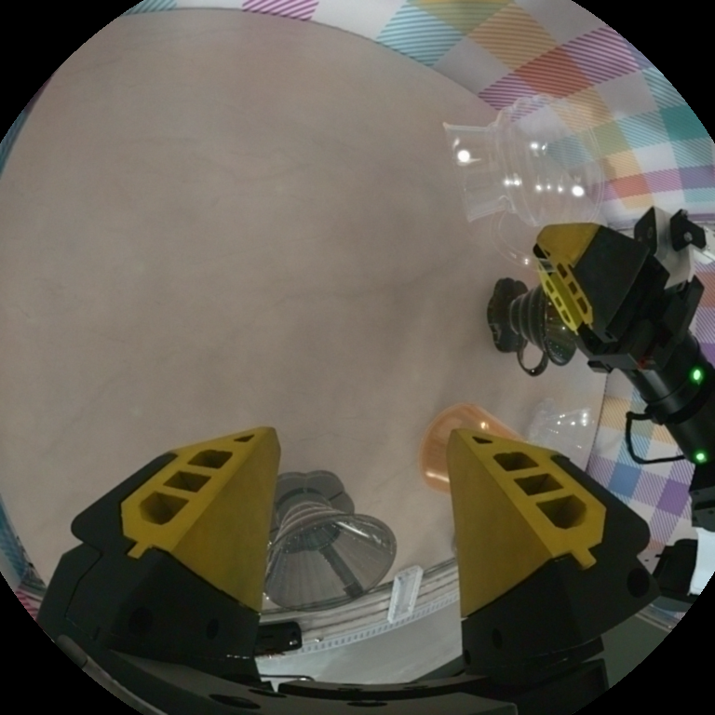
which one closer to camera, the small translucent plastic tray at pixel (406, 599) or point (175, 478)? Answer in JSON.
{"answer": "point (175, 478)"}
what is distance of the clear glass vessel at pixel (499, 162) to the camera
[centimeters] Answer in JSON.
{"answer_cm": 13.4}
How far from the camera would you say point (156, 416) is in centimeters? Answer in JSON.
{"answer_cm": 18.0}
What's the depth to point (675, 365) in centimeters? Answer in JSON.
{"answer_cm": 9.1}
What distance separates point (185, 123) from the camera in centimeters? Answer in JSON.
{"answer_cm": 15.4}
If you measured from the camera, would point (133, 281) or point (365, 496) be closer? Answer in JSON.
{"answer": "point (133, 281)"}
How far away does point (284, 358) sit from the point where this was shot in centimeters? Answer in JSON.
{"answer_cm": 21.9}
How far is the clear glass vessel at pixel (499, 162) from point (365, 496) in centimeters? Answer in JSON.
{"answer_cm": 30.4}
